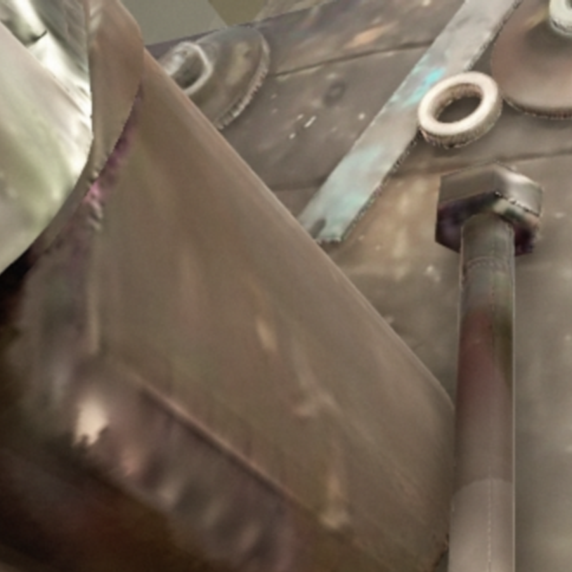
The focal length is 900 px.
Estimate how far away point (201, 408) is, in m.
0.15
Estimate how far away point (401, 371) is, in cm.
20.2
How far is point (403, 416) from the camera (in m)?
0.20
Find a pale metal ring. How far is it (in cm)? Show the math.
Pixel: (493, 96)
Edge pixels: (419, 129), (499, 90)
Span in the image = sqrt((499 - 419)^2 + (129 - 90)^2) = 89 px
Actual span: about 2.8 cm
Depth = focal length * actual span / span in the image = 900 * 2.8 / 89 = 28.3 cm
